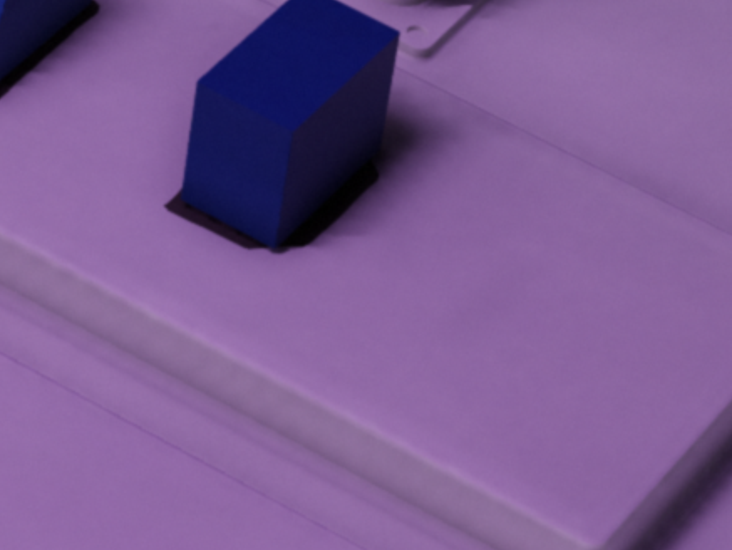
**Question:** What distance is pixel 597,71 from the camera at?
**Answer:** 582 millimeters

**Question:** Depth reading at pixel 411,275?
**Answer:** 540 millimeters

**Question:** Determine the distance from pixel 409,297 to pixel 77,443.
**Answer:** 43 millimeters

**Question:** depth from camera for pixel 667,354
**Answer:** 536 millimeters

**Question:** camera to pixel 77,443 distance pls
**Answer:** 515 millimeters

**Question:** What's the depth of pixel 489,376 in this frame?
**Answer:** 530 millimeters

**Question:** How far away does pixel 541,389 sit from the point where this was shot?
**Answer:** 530 millimeters

**Question:** What's the depth of pixel 409,297 in this frame?
**Answer:** 538 millimeters

